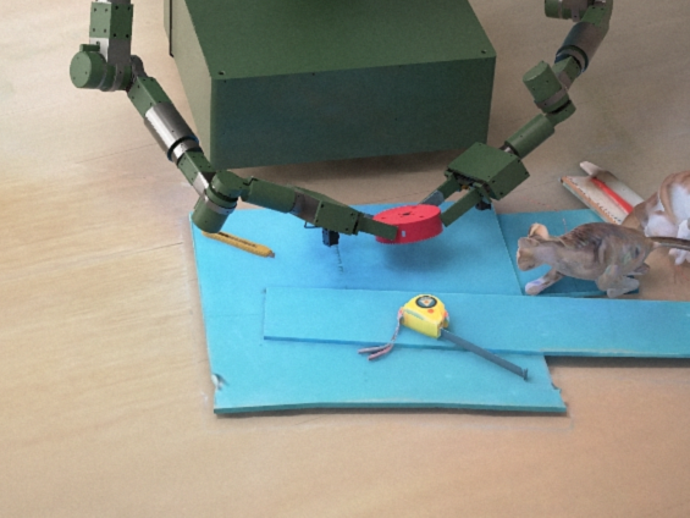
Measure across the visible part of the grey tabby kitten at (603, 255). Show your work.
True size ≈ 11.4 cm
Edges: (602, 290), (604, 222)
Apparent size = √((604 − 602)² + (290 − 222)²) = 68 px
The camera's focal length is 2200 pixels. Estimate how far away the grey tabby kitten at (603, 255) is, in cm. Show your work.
Depth = focal length × true size ÷ apparent size = 2200 × 11.4 ÷ 68 = 368.8 cm
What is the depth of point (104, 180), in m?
3.932
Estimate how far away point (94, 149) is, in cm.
400.9
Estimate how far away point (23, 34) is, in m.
4.323
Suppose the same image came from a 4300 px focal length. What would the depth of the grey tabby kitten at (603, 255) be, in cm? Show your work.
Depth = focal length × true size ÷ apparent size = 4300 × 11.4 ÷ 68 = 720.9 cm
